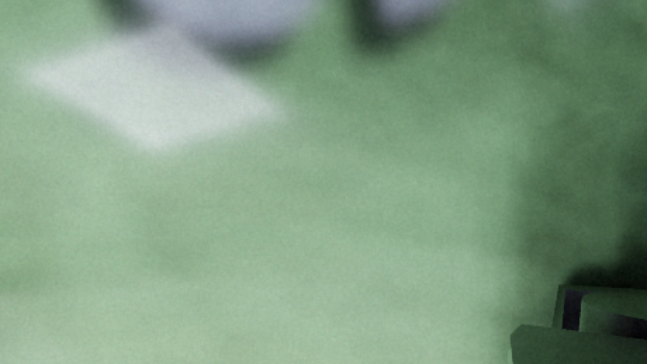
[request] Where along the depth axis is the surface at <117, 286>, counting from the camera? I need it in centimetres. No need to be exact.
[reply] 8 centimetres
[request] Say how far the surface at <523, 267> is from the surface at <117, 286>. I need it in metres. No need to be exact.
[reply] 0.03 metres
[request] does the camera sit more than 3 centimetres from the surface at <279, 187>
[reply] yes
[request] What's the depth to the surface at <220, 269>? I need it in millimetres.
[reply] 79 millimetres
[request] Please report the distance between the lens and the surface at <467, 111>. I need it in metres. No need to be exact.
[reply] 0.08 metres
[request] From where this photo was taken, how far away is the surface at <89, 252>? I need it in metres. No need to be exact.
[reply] 0.08 metres
